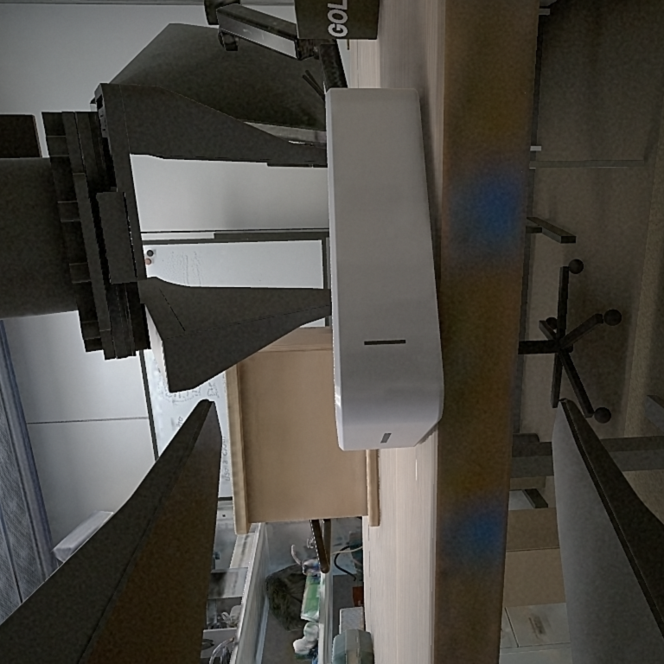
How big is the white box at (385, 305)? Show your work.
True size ≈ 10.4 cm
Edge pixels: (378, 88), (391, 447)
Size in the image = √((391 - 378)² + (447 - 88)²) = 359 px
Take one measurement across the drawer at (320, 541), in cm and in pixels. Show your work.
True size ≈ 3.6 cm
Edge pixels: (320, 525), (320, 570)
Size in the image = 570 - 525 = 45 px
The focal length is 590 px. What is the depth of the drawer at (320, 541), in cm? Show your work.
Depth = focal length × true size / size in the image = 590 × 3.6 / 45 = 47.2 cm
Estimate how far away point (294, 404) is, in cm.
44.8
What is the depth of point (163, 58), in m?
1.134
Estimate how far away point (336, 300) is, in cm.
14.9
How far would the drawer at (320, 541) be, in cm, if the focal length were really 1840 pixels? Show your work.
Depth = focal length × true size / size in the image = 1840 × 3.6 / 45 = 147.2 cm
